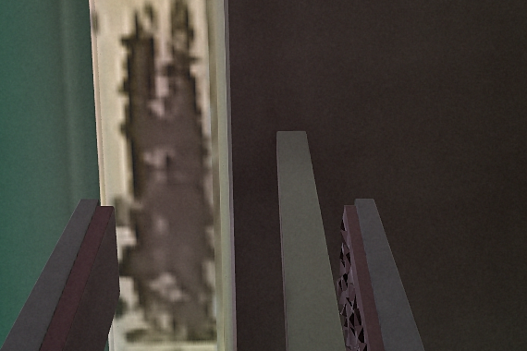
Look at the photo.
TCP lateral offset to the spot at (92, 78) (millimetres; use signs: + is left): 47
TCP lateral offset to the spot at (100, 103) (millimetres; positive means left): 42
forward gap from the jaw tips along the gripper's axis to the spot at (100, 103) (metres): 0.10
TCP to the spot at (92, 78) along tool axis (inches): 4
